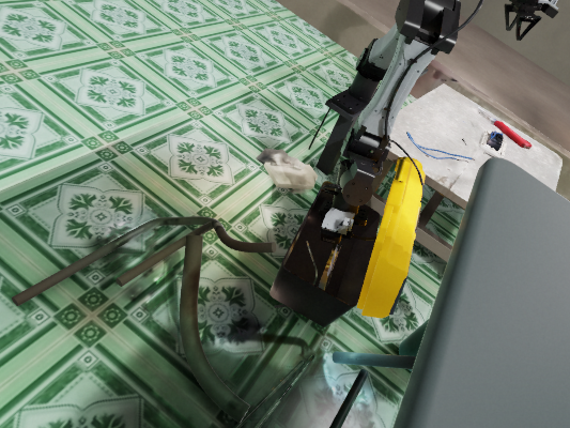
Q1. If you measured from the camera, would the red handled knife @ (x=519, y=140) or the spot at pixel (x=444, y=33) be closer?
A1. The spot at pixel (x=444, y=33).

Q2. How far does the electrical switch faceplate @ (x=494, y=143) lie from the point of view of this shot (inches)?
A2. 41.8 in.

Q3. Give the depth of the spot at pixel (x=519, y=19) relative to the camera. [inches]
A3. 46.8 in.

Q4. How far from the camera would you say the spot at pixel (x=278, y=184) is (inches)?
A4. 41.3 in.

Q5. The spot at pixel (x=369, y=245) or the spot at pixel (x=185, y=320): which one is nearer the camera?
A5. The spot at pixel (x=185, y=320).

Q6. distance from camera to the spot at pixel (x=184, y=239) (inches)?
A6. 27.7 in.

